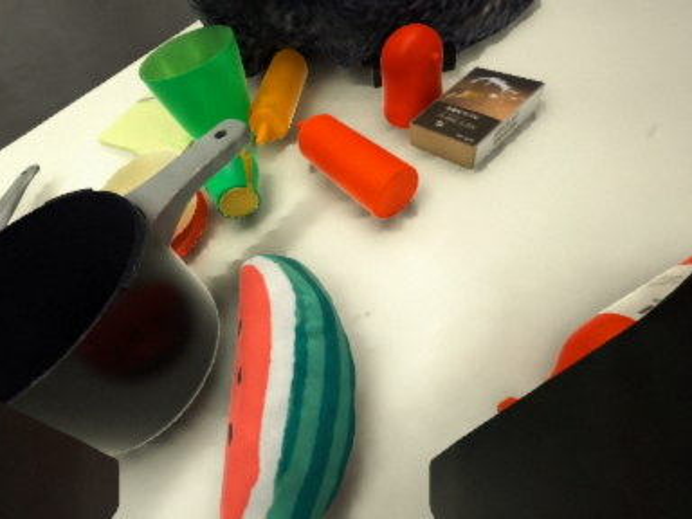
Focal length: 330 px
how about the small printed food box at column 464, row 141, is it farther than 4.4 inches from the camera
A. No
B. Yes
B. Yes
how about the watermelon plushie at column 271, row 440, is it farther than 1.9 inches from the camera
A. No
B. Yes
B. Yes
how about the green cup at column 215, row 94, is it farther than 4 inches from the camera
A. Yes
B. No
A. Yes
how about the black saucepan at column 107, row 373, is it farther than 2 inches from the camera
A. No
B. Yes
B. Yes
how about the orange-yellow toy at column 294, row 69, is it farther than 21 inches from the camera
A. No
B. Yes
A. No
